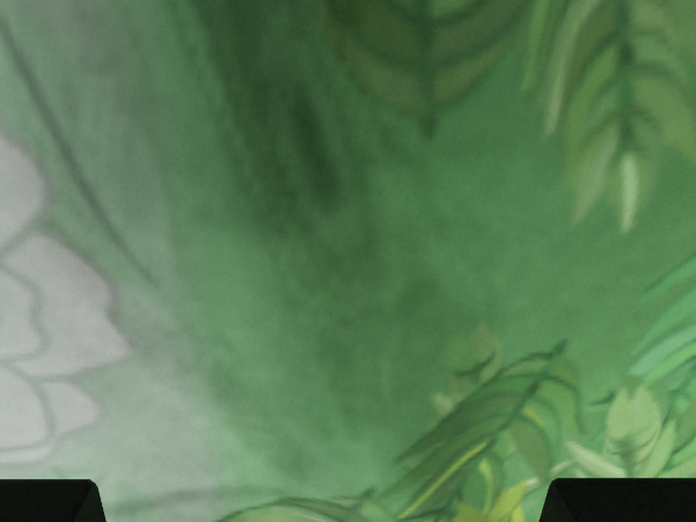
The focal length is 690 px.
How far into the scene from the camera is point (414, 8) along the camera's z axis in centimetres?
9.0

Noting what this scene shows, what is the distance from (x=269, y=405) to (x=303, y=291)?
0.103ft

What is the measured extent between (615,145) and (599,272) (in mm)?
27

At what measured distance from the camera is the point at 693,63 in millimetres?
100

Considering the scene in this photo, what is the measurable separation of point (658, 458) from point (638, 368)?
1.54 inches

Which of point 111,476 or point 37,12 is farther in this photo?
point 111,476

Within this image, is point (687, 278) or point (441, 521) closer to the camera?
point (687, 278)

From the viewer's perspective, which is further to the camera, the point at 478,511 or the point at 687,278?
the point at 478,511

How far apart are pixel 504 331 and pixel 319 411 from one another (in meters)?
0.039

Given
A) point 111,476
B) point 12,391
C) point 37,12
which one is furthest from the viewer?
point 111,476

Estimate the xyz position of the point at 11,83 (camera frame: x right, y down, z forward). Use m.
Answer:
(-0.045, -0.023, 0.091)

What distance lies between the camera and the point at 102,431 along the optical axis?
0.142 meters

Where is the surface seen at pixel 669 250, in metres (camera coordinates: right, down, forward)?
(0.057, -0.002, 0.124)

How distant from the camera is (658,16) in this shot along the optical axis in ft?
0.309

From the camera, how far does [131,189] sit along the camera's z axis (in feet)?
0.316

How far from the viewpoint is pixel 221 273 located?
0.107 metres

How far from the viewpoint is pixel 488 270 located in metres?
0.123

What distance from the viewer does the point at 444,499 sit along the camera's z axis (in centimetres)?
16.4

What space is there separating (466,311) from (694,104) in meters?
0.051

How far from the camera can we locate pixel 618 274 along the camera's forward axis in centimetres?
12.7

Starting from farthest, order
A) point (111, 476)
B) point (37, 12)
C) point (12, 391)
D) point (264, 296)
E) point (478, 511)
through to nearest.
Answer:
point (478, 511)
point (111, 476)
point (12, 391)
point (264, 296)
point (37, 12)

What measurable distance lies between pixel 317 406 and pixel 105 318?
4.2 cm

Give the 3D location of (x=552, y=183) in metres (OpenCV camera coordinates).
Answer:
(0.033, -0.013, 0.111)
